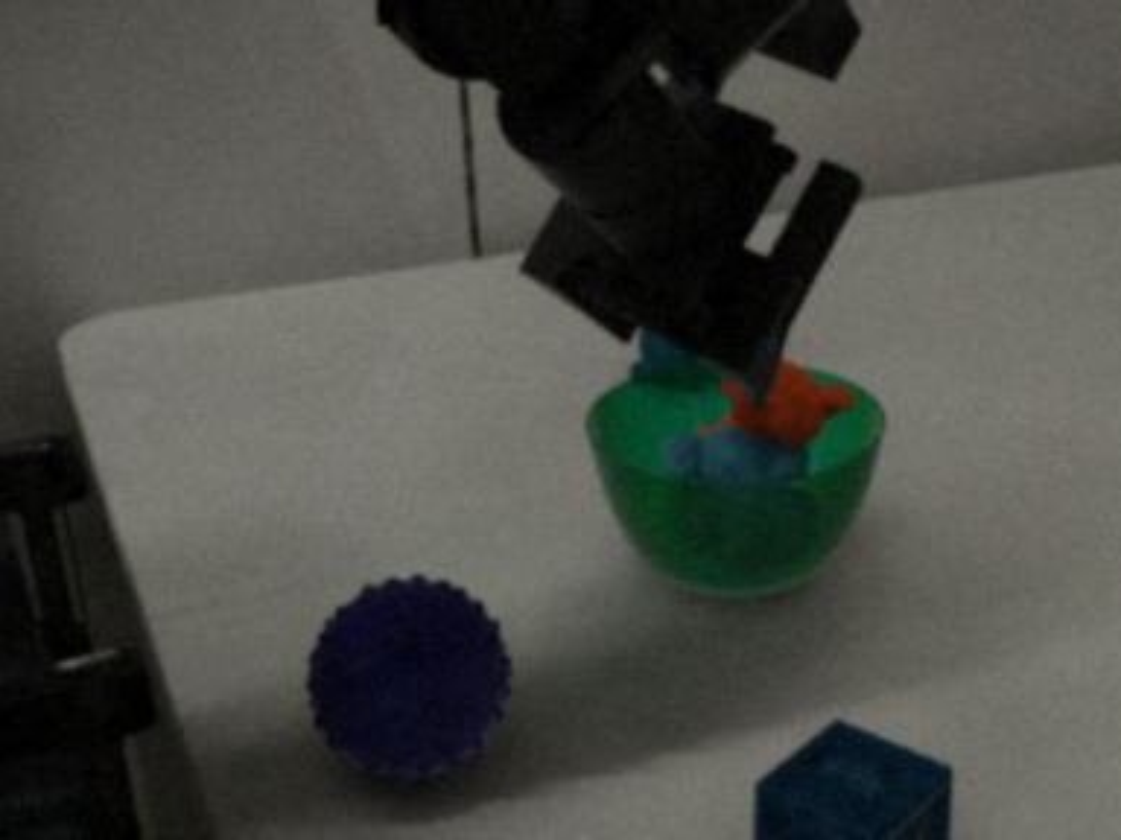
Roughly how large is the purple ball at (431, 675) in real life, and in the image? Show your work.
Real size ≈ 8.3 cm
Endpoints: (307, 689), (510, 667)
Size in pixels = √((510 − 307)² + (689 − 667)²) = 204 px
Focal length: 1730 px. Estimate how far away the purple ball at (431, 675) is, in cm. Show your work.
Depth = focal length × real size / size in pixels = 1730 × 8.3 / 204 = 70.4 cm
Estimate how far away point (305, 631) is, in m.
0.843
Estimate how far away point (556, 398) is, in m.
1.099
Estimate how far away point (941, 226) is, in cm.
141.5
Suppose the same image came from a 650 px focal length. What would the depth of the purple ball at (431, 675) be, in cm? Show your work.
Depth = focal length × real size / size in pixels = 650 × 8.3 / 204 = 26.4 cm
